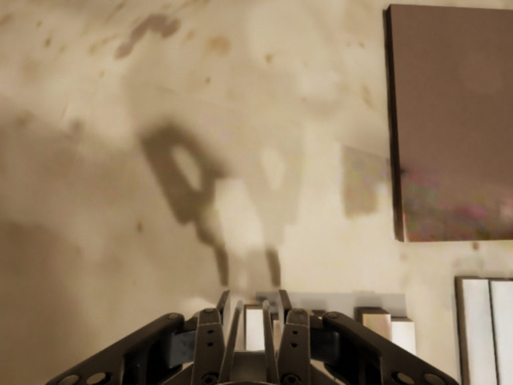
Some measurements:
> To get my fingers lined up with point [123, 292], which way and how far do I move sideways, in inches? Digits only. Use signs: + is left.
4
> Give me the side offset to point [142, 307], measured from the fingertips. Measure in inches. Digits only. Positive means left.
4
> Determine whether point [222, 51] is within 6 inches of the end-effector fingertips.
No.
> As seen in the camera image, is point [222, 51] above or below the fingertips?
Above.
